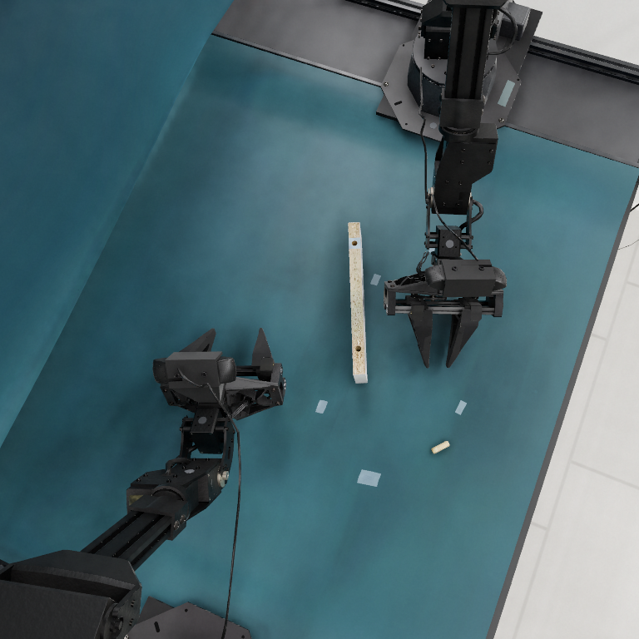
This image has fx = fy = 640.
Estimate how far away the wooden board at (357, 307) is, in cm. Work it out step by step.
Real size ≈ 22.8 cm
Endpoints: (354, 222), (360, 383)
Size in the image = √((360 − 354)² + (383 − 222)²) = 161 px
Depth = focal length × real size ÷ size in the image = 640 × 22.8 ÷ 161 = 90.6 cm
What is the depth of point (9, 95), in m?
0.73
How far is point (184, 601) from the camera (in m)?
0.81
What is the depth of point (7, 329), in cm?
85.3
